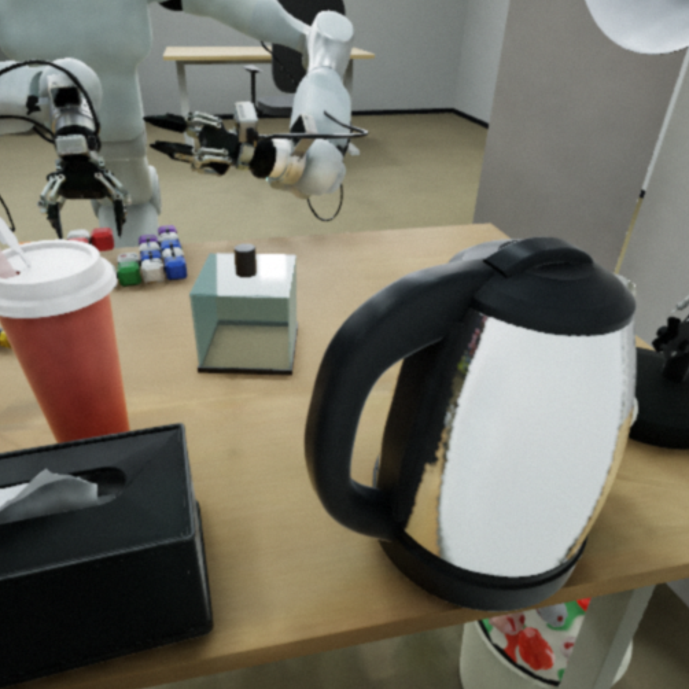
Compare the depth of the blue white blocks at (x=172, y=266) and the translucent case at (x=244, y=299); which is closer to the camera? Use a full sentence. Weighing the blue white blocks at (x=172, y=266) against the translucent case at (x=244, y=299) for camera distance, the nearer is the translucent case.
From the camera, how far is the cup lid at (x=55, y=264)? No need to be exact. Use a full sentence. The depth of the cup lid at (x=55, y=264) is 37 cm.
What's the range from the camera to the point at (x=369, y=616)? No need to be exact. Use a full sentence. By my estimate, the point at (x=369, y=616) is 37 cm from the camera.
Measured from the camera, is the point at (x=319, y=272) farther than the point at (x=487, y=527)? Yes
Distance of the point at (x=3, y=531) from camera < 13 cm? No
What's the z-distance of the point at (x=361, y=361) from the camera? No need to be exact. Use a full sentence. Relative to the camera, the point at (x=361, y=361) sits at a depth of 28 cm.
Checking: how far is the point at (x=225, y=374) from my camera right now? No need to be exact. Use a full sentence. The estimated depth of the point at (x=225, y=374) from the camera is 58 cm.
